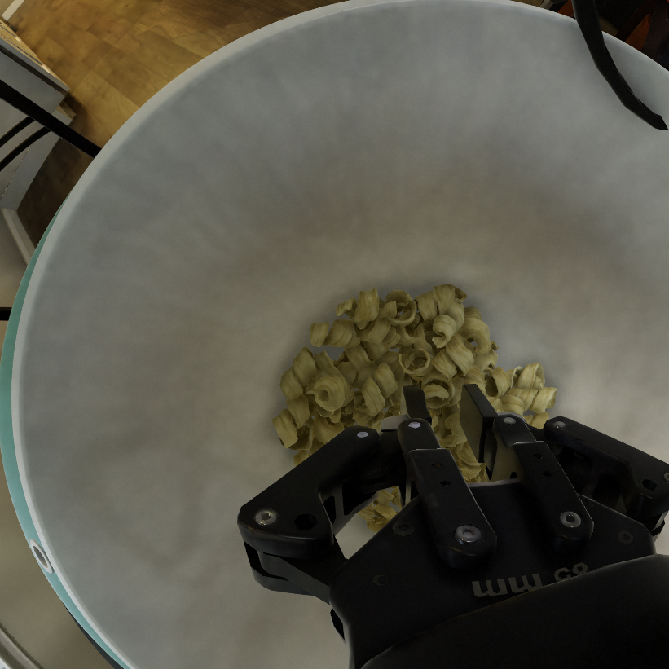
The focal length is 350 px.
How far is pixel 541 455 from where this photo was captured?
8.5 centimetres

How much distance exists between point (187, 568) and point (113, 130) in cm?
154.5

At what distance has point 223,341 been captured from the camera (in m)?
0.144

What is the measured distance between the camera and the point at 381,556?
66 millimetres

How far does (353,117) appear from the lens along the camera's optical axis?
0.285 ft

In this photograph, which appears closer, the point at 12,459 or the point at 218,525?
the point at 12,459

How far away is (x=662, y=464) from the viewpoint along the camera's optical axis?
0.229 ft

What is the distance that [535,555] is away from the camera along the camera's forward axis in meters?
0.058

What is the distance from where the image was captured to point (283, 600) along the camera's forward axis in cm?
14.3

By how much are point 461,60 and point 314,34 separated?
0.130 feet

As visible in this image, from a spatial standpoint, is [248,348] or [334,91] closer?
[334,91]

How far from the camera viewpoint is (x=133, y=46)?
3.384ft

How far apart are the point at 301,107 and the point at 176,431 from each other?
0.127 metres

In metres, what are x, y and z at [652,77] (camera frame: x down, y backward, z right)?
(-0.071, -0.048, 0.086)

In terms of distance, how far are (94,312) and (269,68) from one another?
0.261 feet

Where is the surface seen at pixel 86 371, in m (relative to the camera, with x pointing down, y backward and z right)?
(0.012, -0.090, -0.077)

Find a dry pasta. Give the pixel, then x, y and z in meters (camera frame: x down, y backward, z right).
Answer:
(376,394), at (0.033, -0.188, 0.022)

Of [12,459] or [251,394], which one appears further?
[251,394]
